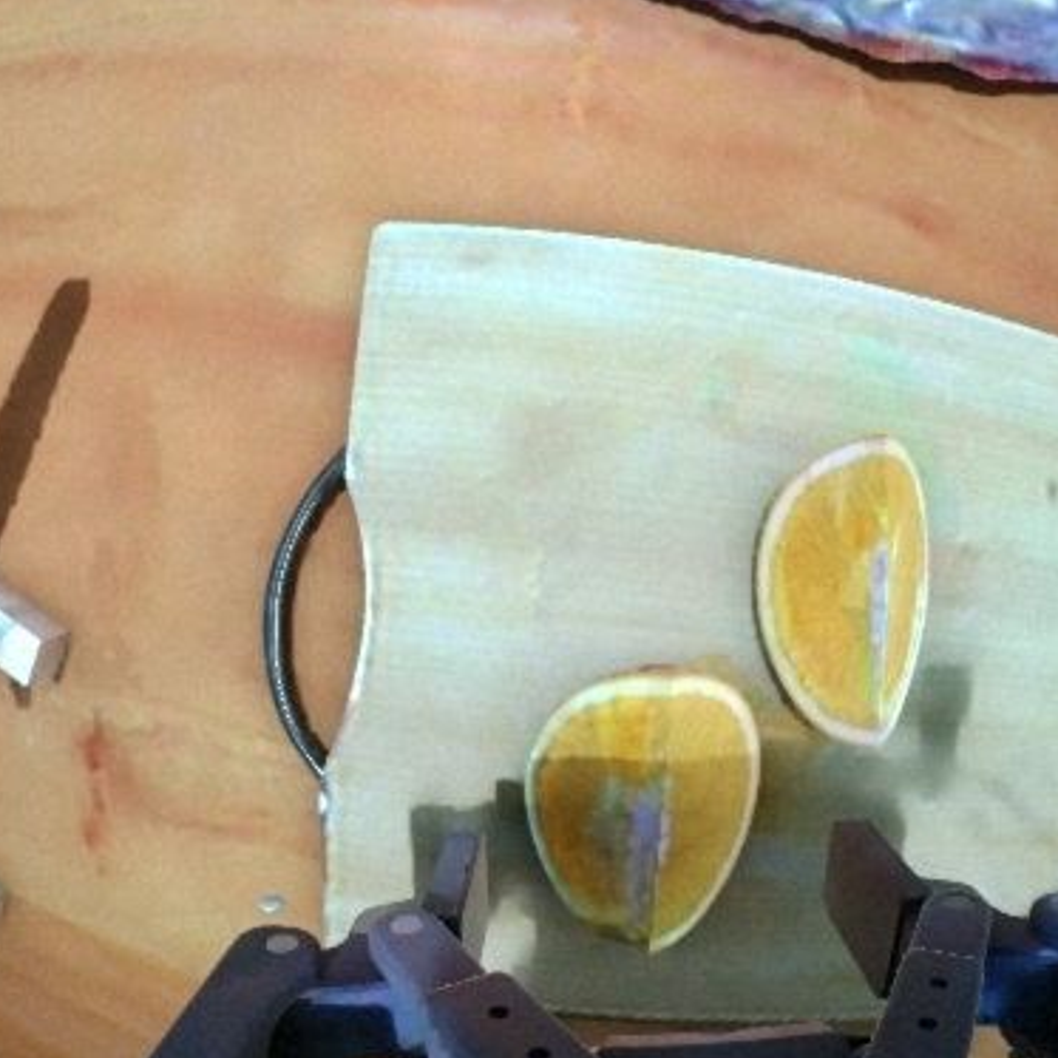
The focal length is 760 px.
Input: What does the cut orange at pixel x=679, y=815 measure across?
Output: To grasp the cut orange at pixel x=679, y=815, the gripper must open about 6.4 cm.
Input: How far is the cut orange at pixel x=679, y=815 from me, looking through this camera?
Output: In camera coordinates, the cut orange at pixel x=679, y=815 has a depth of 17.6 cm.
